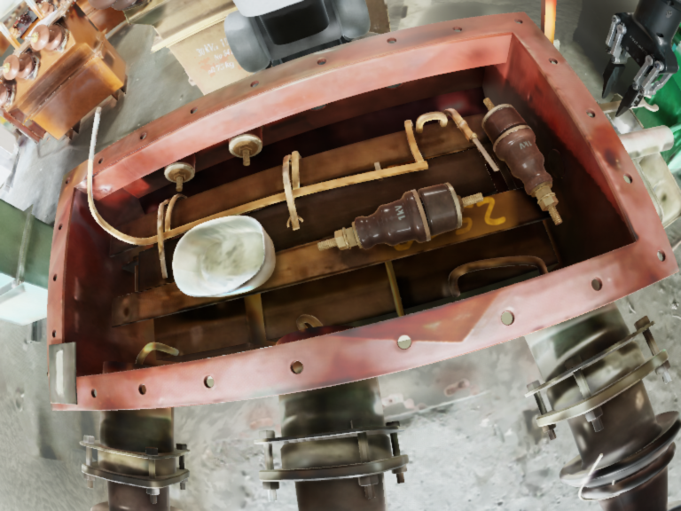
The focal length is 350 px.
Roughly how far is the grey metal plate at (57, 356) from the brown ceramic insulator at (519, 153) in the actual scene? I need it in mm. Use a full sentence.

Going straight from the grey metal plate at (57, 356) to the brown ceramic insulator at (519, 153) covers 588 millimeters.

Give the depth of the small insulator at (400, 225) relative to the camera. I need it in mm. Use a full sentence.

The small insulator at (400, 225) is at a depth of 323 millimeters.

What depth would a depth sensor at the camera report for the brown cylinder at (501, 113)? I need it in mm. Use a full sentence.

The estimated depth of the brown cylinder at (501, 113) from the camera is 337 millimeters.

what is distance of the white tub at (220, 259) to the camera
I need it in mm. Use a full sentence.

Measured from the camera, the white tub at (220, 259) is 398 millimeters away.

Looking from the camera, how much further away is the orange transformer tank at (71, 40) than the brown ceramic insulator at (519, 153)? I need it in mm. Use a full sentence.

The additional distance from the camera to the orange transformer tank at (71, 40), beyond the brown ceramic insulator at (519, 153), is 756 millimeters.

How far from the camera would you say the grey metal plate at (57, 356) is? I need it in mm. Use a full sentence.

The camera is separated from the grey metal plate at (57, 356) by 314 millimeters.

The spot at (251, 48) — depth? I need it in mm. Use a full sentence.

The spot at (251, 48) is at a depth of 558 millimeters.

